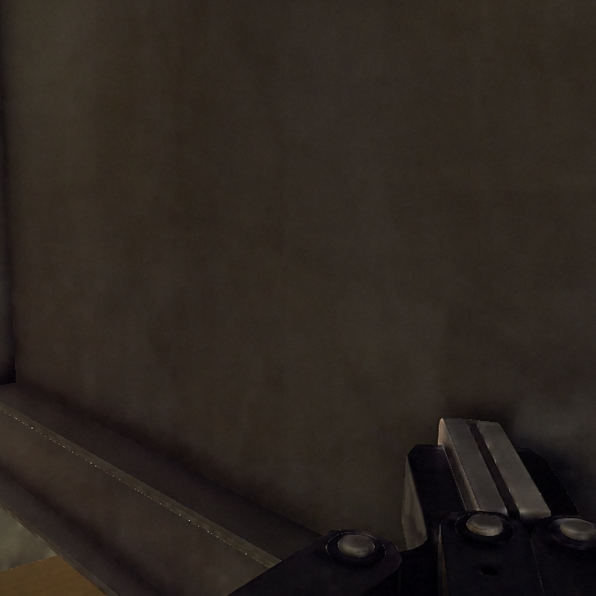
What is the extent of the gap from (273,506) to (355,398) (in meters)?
0.048

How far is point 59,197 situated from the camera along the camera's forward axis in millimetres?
312

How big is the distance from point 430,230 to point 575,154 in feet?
0.117

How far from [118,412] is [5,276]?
10.3 cm

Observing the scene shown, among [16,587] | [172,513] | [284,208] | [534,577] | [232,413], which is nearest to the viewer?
[534,577]

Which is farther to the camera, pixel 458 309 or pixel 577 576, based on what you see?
pixel 458 309

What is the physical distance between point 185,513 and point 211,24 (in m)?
0.131

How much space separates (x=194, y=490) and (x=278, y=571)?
0.454 ft

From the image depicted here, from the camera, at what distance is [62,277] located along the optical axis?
317mm

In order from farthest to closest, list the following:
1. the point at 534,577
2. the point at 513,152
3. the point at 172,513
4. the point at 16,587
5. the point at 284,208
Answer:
1. the point at 16,587
2. the point at 172,513
3. the point at 284,208
4. the point at 513,152
5. the point at 534,577

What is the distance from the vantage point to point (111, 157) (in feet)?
0.910

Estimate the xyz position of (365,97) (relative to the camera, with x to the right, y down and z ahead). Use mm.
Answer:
(15, -43, 183)

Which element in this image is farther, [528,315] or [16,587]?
[16,587]

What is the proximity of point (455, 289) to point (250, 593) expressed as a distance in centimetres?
8.5

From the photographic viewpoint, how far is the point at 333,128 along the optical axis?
7.56 inches

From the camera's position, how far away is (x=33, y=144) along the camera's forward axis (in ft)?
1.071

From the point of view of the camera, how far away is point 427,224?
0.569 feet

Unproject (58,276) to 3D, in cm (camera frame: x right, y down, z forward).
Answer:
(-9.1, -0.8, 32.0)

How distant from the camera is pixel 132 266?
0.273 m

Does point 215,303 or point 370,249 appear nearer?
point 370,249

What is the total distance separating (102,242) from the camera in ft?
0.947

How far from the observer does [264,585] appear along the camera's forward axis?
0.103m

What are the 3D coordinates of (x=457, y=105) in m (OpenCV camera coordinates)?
(0.031, -0.037, 0.164)
